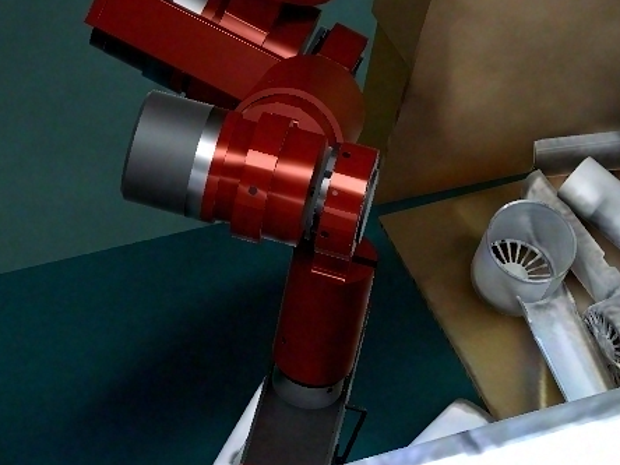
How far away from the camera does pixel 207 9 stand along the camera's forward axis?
1.676 m

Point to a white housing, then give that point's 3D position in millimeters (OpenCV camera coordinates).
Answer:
[577, 373], at (165, 87, 1813)

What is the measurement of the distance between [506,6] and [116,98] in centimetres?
115.3

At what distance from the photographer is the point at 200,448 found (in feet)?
5.797

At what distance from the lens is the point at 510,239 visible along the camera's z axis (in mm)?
1869

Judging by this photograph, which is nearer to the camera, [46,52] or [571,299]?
[571,299]

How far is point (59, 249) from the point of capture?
2746 mm

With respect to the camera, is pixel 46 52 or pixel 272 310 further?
pixel 46 52

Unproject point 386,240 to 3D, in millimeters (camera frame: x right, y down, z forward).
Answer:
(48, 5, 1877)

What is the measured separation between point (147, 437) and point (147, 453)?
0.011m

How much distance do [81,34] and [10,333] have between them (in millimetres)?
1135

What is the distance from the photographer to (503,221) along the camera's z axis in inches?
72.43

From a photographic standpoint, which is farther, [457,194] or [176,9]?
[457,194]

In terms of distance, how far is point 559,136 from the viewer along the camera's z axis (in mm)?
1900

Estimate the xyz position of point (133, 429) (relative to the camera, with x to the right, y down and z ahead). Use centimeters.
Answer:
(-10.6, 11.8, 176.9)

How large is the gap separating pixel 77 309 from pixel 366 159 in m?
0.423

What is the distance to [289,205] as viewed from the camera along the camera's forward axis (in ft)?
4.700

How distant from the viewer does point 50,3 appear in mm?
2924
